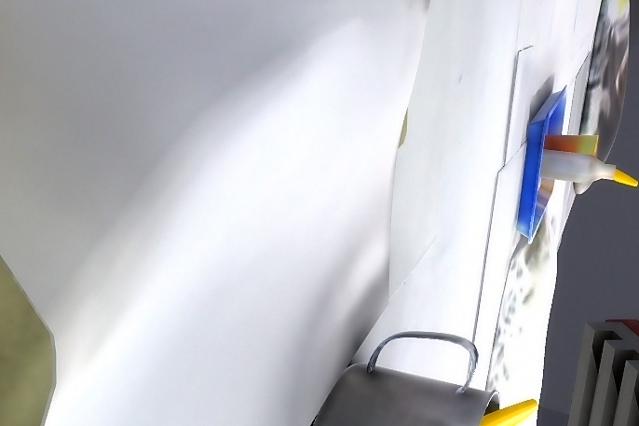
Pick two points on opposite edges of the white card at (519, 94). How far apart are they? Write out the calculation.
True size ≈ 14.8 cm
Opposite edges: (511, 158), (525, 48)
Size in pixels = √((525 − 511)² + (158 − 48)²) = 111 px
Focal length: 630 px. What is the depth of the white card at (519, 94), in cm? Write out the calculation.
Depth = focal length × true size ÷ size in pixels = 630 × 14.8 ÷ 111 = 84.0 cm
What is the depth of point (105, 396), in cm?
17.3
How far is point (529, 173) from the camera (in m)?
0.99
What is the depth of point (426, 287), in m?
0.58
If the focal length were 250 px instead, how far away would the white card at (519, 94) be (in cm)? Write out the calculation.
Depth = focal length × true size ÷ size in pixels = 250 × 14.8 ÷ 111 = 33.3 cm
